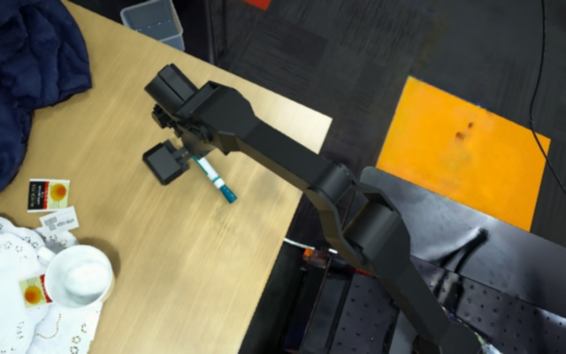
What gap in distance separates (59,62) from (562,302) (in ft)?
3.37

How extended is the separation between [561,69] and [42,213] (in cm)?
204.2

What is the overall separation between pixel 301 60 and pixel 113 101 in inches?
41.82

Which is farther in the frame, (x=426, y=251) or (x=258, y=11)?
(x=258, y=11)

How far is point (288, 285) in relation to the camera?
160.1 cm

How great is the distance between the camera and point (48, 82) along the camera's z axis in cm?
84.8

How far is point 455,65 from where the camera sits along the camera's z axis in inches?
77.37

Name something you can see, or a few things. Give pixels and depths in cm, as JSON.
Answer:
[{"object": "tea packet", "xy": [53, 196], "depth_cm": 84.3}, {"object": "white sugar packet", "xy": [53, 225], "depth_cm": 82.7}, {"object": "white mug", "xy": [64, 283], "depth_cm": 78.8}, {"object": "marker", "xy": [219, 183], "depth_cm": 88.3}, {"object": "doily", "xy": [32, 234], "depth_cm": 80.3}]

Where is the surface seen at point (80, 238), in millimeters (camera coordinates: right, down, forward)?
(-343, 104, 832)

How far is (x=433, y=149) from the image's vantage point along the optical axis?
6.021 ft

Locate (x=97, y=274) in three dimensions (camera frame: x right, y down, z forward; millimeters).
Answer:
(-306, 161, 813)

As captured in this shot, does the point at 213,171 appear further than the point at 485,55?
No

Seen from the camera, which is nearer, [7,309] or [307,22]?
[7,309]

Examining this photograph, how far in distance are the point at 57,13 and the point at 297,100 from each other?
3.309 feet

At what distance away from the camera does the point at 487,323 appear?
0.88 meters

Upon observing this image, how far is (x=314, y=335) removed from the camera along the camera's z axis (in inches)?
32.99

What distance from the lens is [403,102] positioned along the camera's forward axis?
1876 millimetres

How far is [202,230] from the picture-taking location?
0.87m
